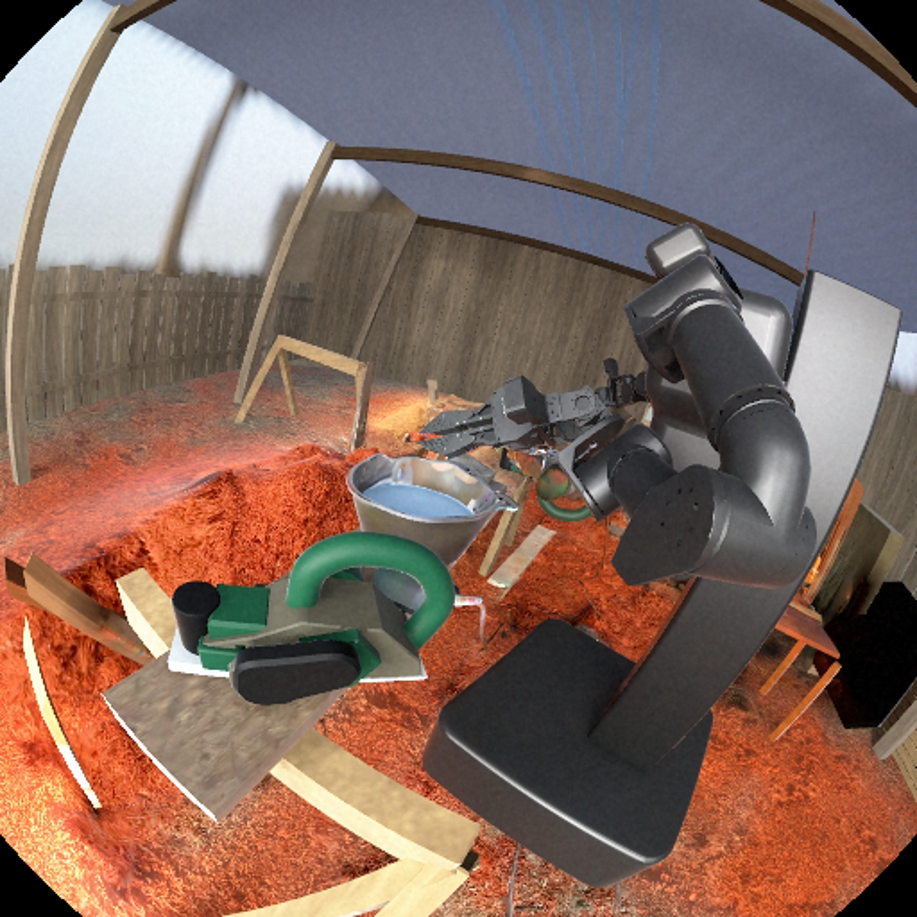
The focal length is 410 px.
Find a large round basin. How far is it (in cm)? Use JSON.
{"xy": [459, 498], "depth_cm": 73.4}
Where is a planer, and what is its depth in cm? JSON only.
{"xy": [334, 609], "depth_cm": 35.2}
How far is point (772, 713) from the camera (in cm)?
116.8
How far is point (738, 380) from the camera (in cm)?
26.4
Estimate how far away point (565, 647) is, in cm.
103.9
